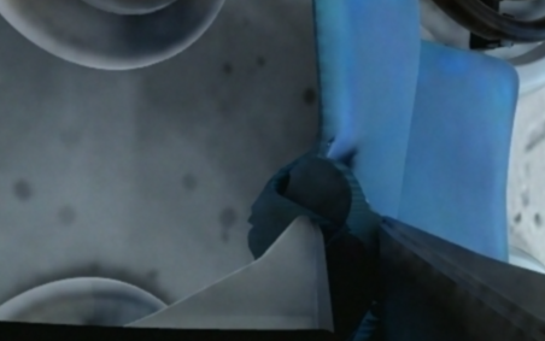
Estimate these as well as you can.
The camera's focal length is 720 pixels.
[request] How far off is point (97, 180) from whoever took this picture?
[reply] around 13.9 cm
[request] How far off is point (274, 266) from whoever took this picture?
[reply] around 6.6 cm
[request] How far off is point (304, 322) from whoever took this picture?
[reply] around 4.6 cm
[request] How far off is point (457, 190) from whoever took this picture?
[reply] around 16.8 cm
